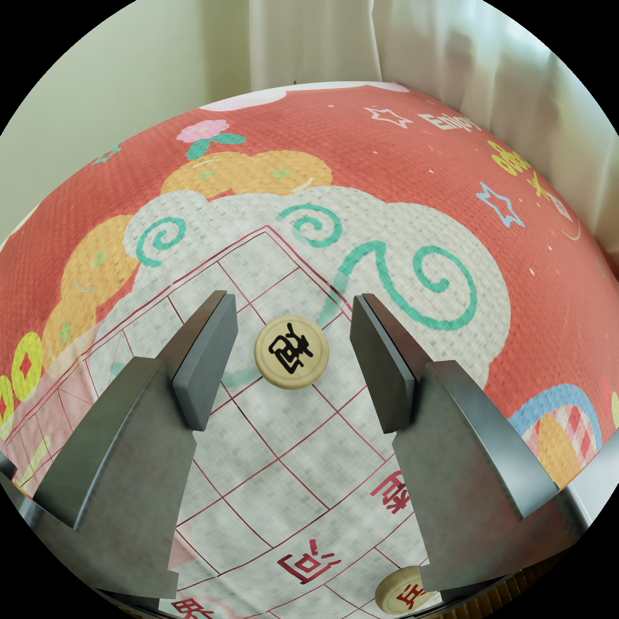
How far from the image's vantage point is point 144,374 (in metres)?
0.030

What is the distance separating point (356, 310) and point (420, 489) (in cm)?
5.3

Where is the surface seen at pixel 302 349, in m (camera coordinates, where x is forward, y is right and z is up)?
(0.088, -0.003, -0.014)

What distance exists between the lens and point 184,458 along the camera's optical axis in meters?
0.037

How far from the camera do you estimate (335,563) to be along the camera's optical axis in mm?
61

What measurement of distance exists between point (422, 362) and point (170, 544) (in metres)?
0.059

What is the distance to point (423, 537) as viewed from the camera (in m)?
0.026

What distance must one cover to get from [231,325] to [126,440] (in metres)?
0.050

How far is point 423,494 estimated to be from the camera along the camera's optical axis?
1.21 inches

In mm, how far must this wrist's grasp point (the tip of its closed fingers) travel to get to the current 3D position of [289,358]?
17

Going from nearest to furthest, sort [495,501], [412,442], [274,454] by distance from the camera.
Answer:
1. [495,501]
2. [412,442]
3. [274,454]

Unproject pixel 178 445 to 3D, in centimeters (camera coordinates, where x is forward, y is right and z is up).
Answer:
(3.6, -2.4, -2.5)

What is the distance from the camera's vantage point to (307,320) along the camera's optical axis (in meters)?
0.093

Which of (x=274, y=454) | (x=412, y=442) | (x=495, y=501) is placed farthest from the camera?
(x=274, y=454)

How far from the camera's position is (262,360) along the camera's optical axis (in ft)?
0.279

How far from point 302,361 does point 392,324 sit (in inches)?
1.50

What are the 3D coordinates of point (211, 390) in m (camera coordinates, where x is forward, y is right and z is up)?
(0.050, -0.022, -0.018)

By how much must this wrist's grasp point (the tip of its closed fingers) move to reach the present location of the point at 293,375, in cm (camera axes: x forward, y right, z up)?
(0.4, -0.1, -2.1)

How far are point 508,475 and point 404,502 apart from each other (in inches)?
3.40

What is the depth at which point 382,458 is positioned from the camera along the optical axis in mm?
82

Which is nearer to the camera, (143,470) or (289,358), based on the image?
(143,470)

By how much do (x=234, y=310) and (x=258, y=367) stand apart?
0.078 ft

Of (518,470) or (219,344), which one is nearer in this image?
(518,470)

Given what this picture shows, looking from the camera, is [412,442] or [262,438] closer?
[412,442]

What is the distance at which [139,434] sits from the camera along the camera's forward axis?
0.081ft

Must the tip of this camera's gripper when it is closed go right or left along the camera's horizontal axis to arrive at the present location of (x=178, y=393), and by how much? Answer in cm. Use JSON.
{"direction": "left", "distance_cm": 1.8}
